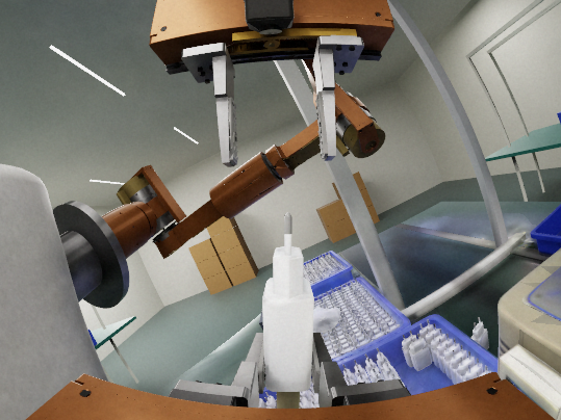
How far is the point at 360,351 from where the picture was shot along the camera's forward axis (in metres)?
0.538

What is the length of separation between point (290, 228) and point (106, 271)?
30.7cm

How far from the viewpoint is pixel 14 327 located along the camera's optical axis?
12.0cm

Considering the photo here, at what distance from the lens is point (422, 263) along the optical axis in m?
0.999

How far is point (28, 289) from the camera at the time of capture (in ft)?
0.498

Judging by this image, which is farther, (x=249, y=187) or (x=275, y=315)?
(x=249, y=187)

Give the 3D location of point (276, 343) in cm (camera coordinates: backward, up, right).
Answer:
(-11.7, -6.3, -0.2)

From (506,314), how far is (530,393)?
0.081 metres

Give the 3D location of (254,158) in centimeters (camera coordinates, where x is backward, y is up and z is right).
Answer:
(-43.5, 8.4, -4.3)

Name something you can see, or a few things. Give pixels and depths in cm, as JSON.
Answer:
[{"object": "white charger", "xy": [289, 295], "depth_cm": 11.8}]

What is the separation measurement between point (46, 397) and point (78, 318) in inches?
3.83

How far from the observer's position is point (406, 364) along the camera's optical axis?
19.97 inches

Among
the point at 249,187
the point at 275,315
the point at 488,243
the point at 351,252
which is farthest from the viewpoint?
the point at 351,252

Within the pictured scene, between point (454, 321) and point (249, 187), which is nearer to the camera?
point (249, 187)

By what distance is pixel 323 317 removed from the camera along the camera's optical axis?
2.256ft

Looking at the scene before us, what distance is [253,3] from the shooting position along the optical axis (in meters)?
0.104

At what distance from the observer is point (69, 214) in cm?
28.6

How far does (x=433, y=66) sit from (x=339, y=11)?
32.21 inches
